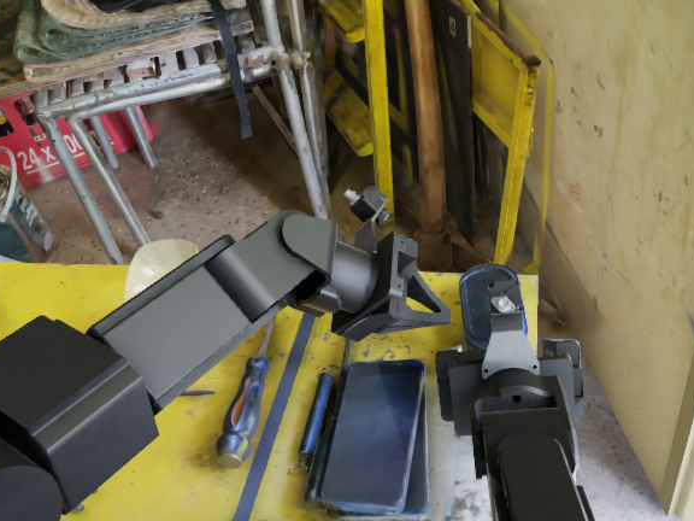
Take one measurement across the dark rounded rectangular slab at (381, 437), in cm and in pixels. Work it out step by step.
Actual size ≈ 7.3 cm
Edges: (333, 430), (414, 443)
Size in pixels = √((414 - 333)² + (443 - 430)²) = 82 px
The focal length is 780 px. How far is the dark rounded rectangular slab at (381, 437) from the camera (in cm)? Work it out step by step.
Distance = focal length · actual size / size in pixels = 780 · 7.3 / 82 = 69.4 cm
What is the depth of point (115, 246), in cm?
148.8
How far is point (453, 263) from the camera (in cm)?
151.1
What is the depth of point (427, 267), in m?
1.443
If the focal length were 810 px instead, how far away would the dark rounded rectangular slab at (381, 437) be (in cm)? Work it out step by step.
Distance = focal length · actual size / size in pixels = 810 · 7.3 / 82 = 72.1 cm
